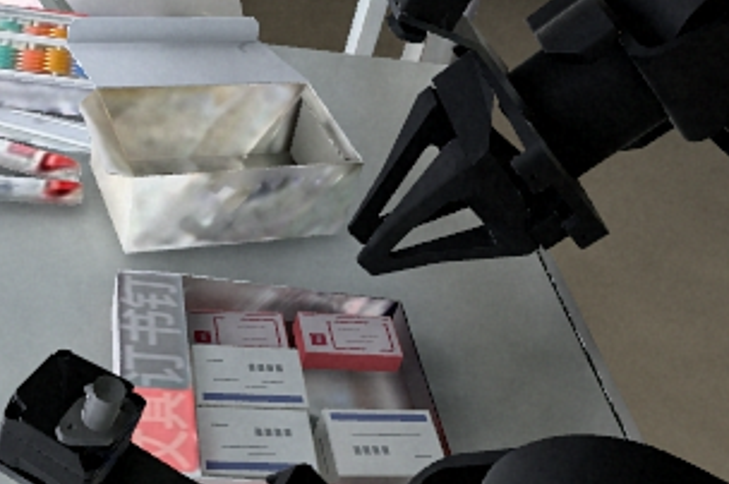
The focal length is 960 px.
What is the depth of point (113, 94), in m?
0.566
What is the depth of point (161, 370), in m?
0.443
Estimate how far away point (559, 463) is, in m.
0.194
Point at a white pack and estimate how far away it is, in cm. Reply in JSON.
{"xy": [229, 382], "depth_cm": 45.0}
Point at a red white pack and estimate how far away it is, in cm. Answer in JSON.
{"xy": [315, 348], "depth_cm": 49.4}
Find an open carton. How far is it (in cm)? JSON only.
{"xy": [243, 132], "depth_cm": 61.9}
